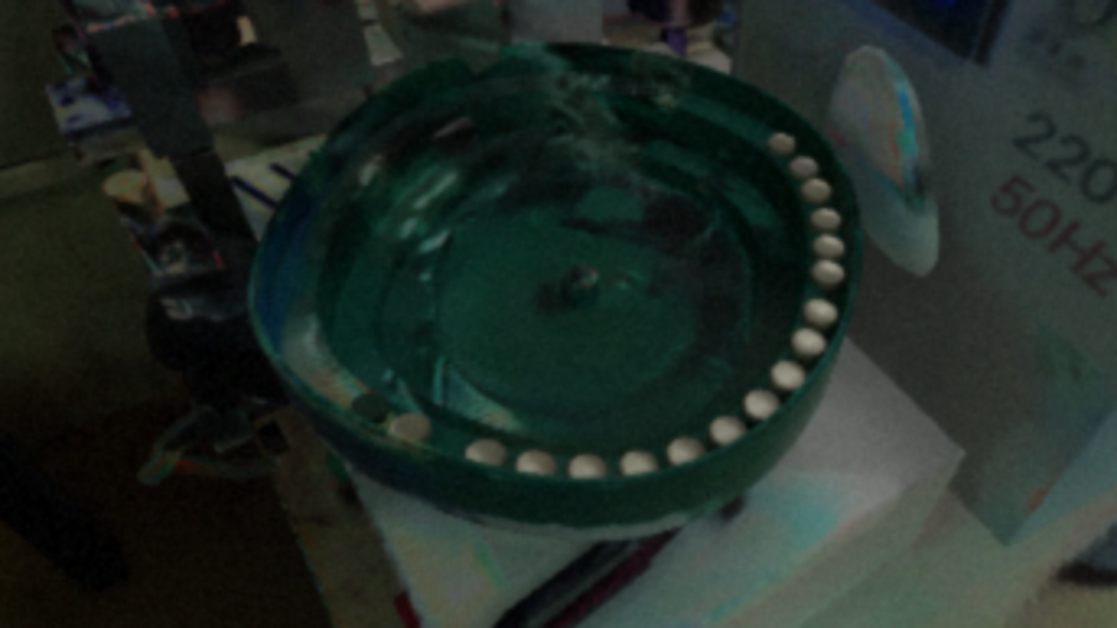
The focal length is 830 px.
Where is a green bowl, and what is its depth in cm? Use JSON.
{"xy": [460, 281], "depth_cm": 42.5}
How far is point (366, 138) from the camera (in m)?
0.43
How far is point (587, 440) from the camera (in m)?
0.37
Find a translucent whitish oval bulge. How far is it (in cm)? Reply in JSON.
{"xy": [884, 135], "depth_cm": 40.8}
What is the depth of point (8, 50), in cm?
154.4
